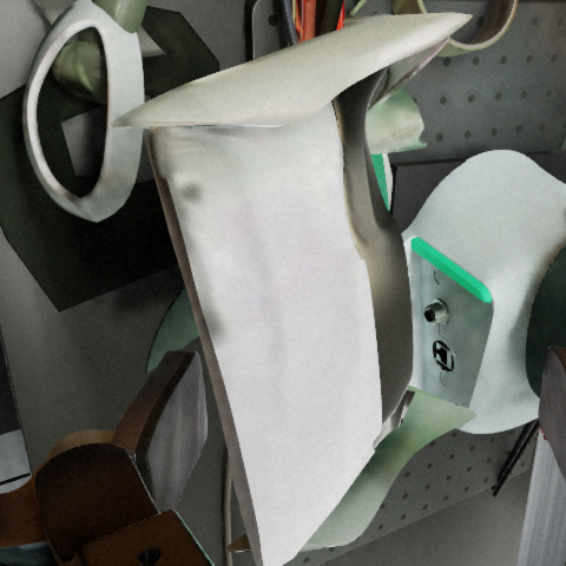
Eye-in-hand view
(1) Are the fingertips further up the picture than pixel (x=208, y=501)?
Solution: yes
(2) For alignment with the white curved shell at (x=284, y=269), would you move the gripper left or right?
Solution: left
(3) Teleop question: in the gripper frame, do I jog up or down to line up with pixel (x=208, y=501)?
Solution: down
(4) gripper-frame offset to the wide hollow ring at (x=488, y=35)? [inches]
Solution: right: 3.1 in / up: 2.8 in / forward: 12.2 in
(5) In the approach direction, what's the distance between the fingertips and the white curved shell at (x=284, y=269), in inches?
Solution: 1.5 in
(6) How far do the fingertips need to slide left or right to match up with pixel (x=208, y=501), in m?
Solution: left: 0.119 m
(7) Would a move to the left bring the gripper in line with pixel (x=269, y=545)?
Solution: yes
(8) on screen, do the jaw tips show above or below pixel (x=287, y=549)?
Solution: above
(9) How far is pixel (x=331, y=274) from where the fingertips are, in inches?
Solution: 2.0 in
